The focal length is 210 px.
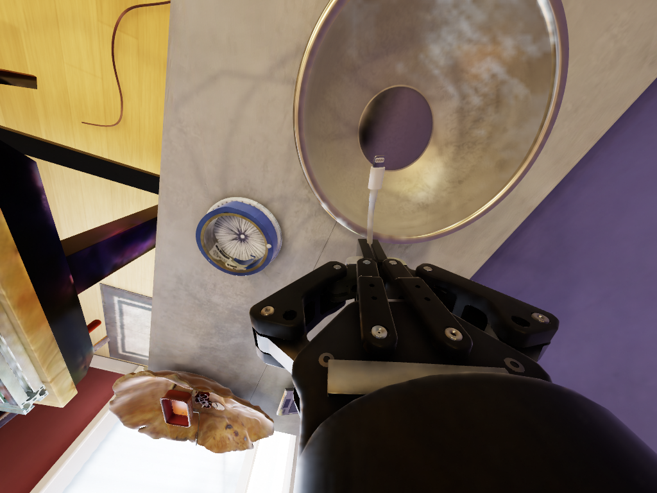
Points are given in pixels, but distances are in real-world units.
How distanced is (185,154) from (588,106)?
1.437ft

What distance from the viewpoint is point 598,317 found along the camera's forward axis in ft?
0.627

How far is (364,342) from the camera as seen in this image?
0.227 ft

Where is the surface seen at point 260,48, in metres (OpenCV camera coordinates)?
(-0.065, -0.189, 0.197)

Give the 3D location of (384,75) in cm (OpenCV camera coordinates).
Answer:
(5.4, -16.6, 20.0)

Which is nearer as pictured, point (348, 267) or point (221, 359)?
point (348, 267)

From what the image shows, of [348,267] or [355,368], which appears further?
[348,267]

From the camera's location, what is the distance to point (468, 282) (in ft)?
0.347

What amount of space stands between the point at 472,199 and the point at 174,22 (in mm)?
324

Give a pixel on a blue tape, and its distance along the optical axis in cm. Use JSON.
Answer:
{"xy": [211, 251], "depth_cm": 26.5}

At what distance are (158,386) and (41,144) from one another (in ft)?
3.667

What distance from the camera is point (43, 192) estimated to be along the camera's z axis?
326mm

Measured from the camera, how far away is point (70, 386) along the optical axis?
1.519 ft

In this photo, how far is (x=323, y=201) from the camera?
185 millimetres

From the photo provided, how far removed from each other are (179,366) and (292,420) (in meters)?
0.300

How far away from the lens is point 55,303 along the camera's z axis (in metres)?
0.389

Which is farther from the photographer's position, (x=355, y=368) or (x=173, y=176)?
(x=173, y=176)

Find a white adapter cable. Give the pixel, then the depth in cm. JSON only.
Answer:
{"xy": [377, 182], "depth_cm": 12.7}

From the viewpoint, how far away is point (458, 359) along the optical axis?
0.067 meters
